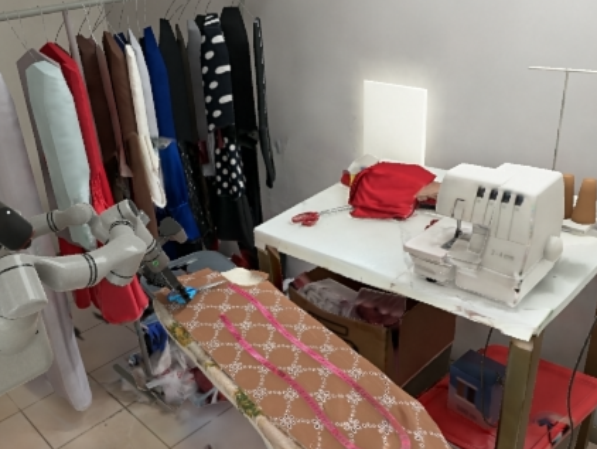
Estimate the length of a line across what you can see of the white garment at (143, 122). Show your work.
True size ~ 55.6 cm
Edge pixels: (128, 45), (160, 206)
Apparent size = sqrt((160 - 128)**2 + (206 - 45)**2) = 164 px
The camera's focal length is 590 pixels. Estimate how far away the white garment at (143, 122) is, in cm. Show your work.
Distance = focal length * true size / apparent size = 590 * 55.6 / 164 = 200.0 cm
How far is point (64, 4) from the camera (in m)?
1.92
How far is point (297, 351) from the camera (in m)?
1.46
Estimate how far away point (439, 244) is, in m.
1.50
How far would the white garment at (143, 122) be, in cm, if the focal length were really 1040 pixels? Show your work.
Distance = focal length * true size / apparent size = 1040 * 55.6 / 164 = 352.6 cm
